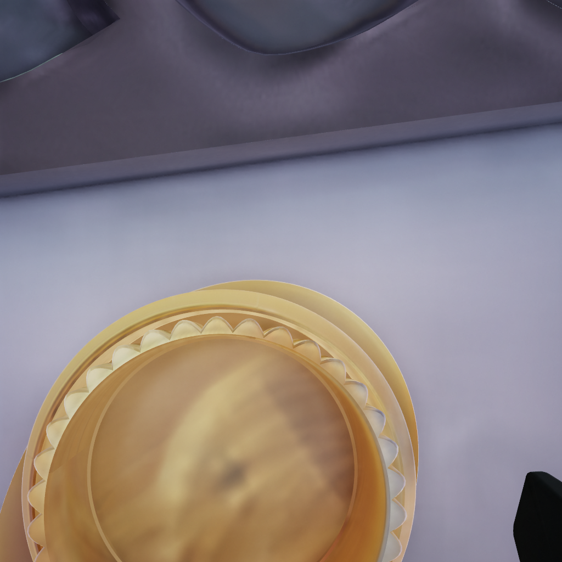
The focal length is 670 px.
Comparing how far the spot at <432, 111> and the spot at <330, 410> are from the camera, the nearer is the spot at <330, 410>.
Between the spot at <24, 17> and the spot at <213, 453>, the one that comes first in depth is the spot at <213, 453>.
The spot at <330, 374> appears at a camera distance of 12.4 centimeters.
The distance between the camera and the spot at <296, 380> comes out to 16.0 centimeters.
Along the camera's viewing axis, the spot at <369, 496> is 14.0 centimeters out.
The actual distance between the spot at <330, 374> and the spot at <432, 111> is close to 10.5 centimeters.
